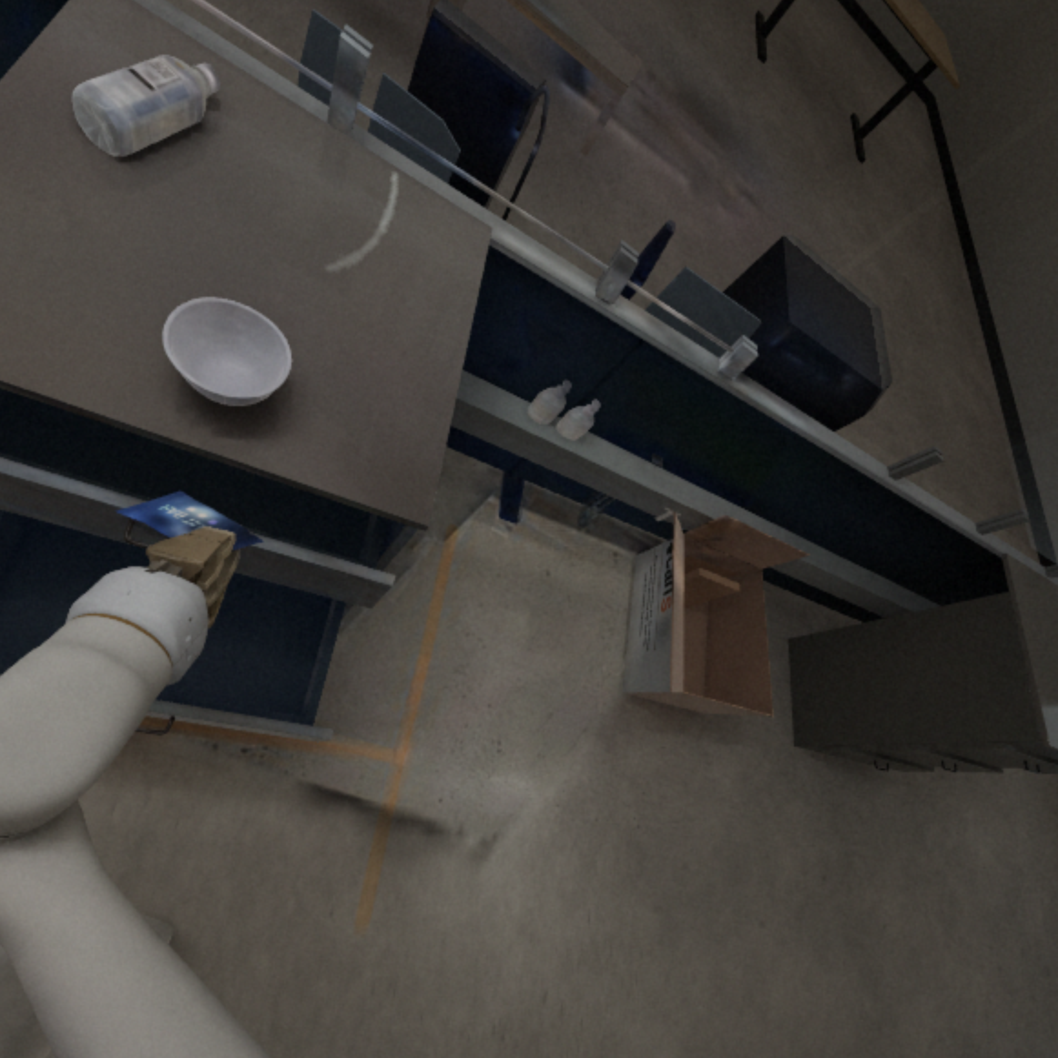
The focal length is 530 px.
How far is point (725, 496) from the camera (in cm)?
176.7
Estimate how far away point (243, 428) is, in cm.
67.4
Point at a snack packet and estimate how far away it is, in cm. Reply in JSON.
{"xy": [170, 510], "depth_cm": 54.1}
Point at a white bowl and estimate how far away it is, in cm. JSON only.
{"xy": [219, 332], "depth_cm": 65.9}
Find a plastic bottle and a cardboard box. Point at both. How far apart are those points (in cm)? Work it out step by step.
Plastic bottle: at (122, 99), depth ≈ 64.9 cm
Cardboard box: at (711, 610), depth ≈ 221.8 cm
Difference across the image ≈ 142.2 cm
Depth difference = 221.8 − 64.9 = 156.9 cm
Total distance = √(difference across the image² + depth difference²) = √(142.2² + 156.9²) = 211.8 cm
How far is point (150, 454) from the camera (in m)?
0.82
